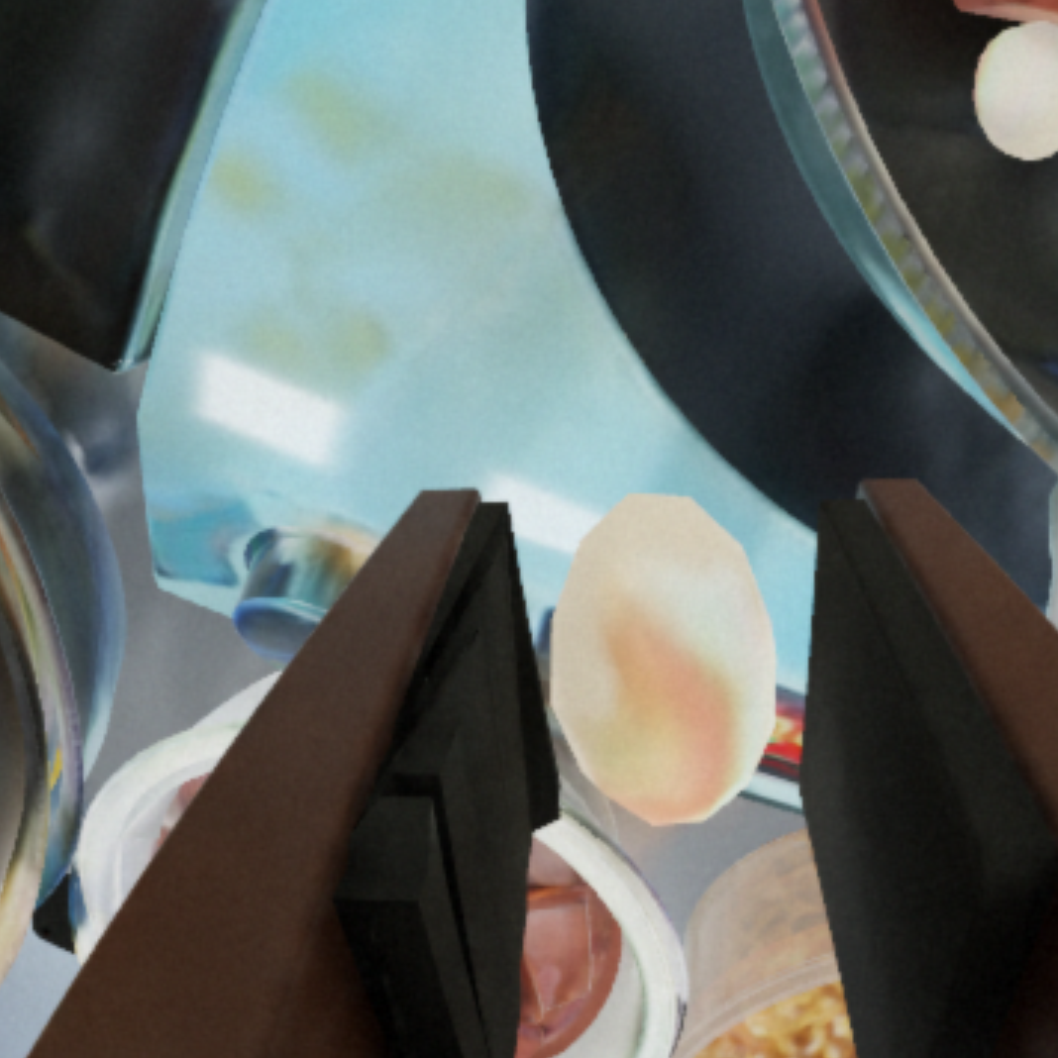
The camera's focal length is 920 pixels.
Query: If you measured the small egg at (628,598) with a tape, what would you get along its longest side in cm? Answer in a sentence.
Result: The longest measurement of the small egg at (628,598) is around 2.6 cm.
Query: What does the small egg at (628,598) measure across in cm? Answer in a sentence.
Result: The small egg at (628,598) has a width of 1.8 cm.
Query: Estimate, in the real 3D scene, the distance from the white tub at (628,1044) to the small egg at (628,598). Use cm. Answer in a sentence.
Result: A string stretched from the white tub at (628,1044) to the small egg at (628,598) would measure 21.4 cm.
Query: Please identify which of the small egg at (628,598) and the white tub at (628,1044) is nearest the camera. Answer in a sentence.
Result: Checking the small egg at (628,598) against the white tub at (628,1044), the one with less depth is the small egg.
